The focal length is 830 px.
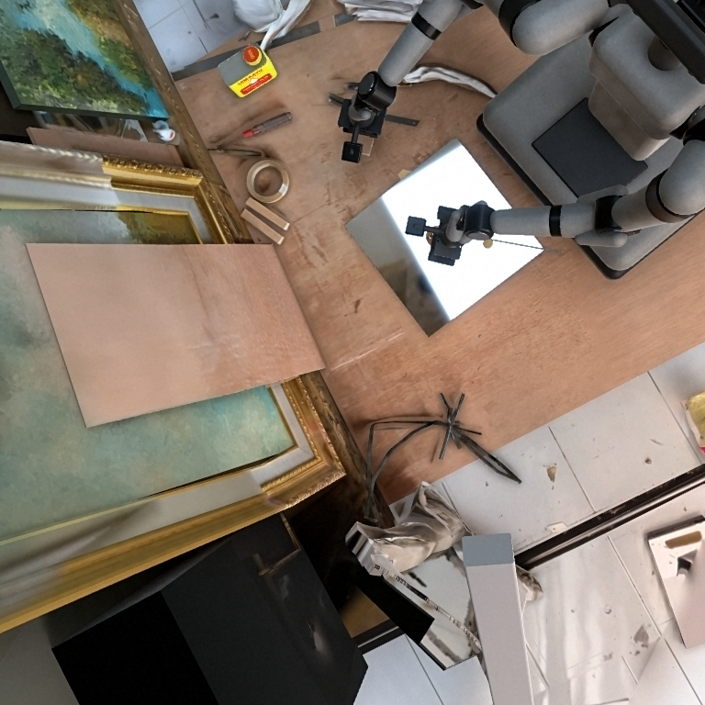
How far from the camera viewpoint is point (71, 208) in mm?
1596

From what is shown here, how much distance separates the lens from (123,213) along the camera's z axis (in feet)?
5.691

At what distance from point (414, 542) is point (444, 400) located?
0.383 metres

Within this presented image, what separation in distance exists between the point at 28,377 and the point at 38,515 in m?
0.230

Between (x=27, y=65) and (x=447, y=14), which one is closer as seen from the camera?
(x=447, y=14)

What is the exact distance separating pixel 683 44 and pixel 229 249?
1.078 metres

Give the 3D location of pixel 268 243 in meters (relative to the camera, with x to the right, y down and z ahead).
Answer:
(-0.209, -0.270, 2.069)

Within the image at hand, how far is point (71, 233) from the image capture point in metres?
1.569

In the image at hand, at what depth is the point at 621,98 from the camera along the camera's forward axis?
1.403m

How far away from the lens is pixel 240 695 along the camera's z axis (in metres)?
1.352

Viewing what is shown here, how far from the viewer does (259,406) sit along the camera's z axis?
184.1 cm

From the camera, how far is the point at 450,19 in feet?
5.340

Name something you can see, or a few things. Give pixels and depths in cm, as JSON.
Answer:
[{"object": "long steel ruler", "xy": [320, 23], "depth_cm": 205.6}, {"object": "white cloth strip", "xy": [465, 81], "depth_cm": 198.0}, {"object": "leaning plywood panel", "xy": [205, 344], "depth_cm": 171.9}, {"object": "yellow glue can", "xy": [263, 71], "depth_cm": 201.2}, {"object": "black plastic strap", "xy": [455, 430], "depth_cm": 199.3}]

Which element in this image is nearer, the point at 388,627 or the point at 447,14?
the point at 447,14

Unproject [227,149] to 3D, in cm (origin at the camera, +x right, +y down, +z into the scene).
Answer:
(-31.5, -51.1, 209.1)

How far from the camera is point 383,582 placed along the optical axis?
1.674 m

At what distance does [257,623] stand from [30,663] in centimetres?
42.3

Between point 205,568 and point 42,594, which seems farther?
point 205,568
